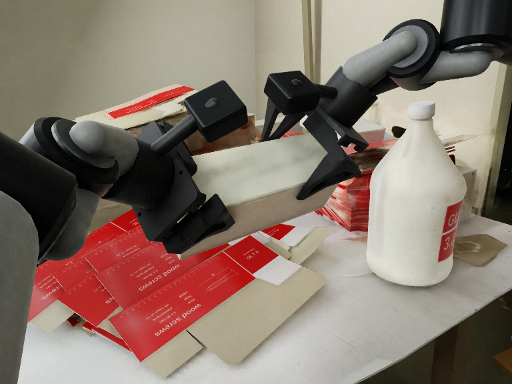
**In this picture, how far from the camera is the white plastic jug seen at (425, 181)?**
Approx. 540 millimeters

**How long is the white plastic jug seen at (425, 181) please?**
Approx. 283 millimeters

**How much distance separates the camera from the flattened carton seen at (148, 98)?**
Approx. 1022 millimeters

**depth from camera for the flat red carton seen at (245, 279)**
Approx. 643 millimeters

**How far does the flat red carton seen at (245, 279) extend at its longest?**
Approx. 311 millimeters

